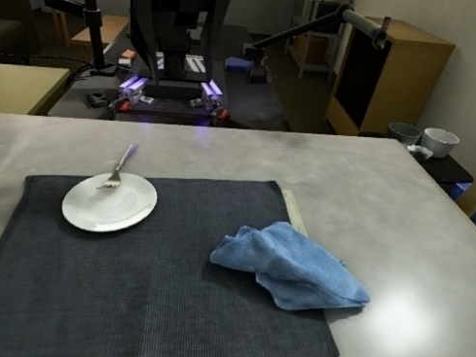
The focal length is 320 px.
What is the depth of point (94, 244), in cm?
44.4
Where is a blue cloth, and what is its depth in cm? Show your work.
Pixel: (278, 244)
Endpoints: (236, 233), (347, 307)
Apparent span = √((347 - 236)² + (307 - 233)²) = 133 px
Real span ≈ 17.8 cm
Distance = focal length × real span / apparent span = 320 × 17.8 / 133 = 42.8 cm
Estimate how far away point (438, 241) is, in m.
0.525
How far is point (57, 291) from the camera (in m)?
0.383
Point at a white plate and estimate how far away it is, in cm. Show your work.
Pixel: (134, 205)
Endpoints: (62, 202), (155, 202)
Apparent span = 155 - 62 = 93 px
Real span ≈ 13.8 cm
Distance = focal length × real span / apparent span = 320 × 13.8 / 93 = 47.5 cm
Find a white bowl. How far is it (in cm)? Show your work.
Pixel: (446, 139)
Endpoints: (425, 130), (450, 151)
Apparent span = √((450 - 425)² + (151 - 130)²) = 33 px
Real span ≈ 14.0 cm
Distance = focal length × real span / apparent span = 320 × 14.0 / 33 = 135.8 cm
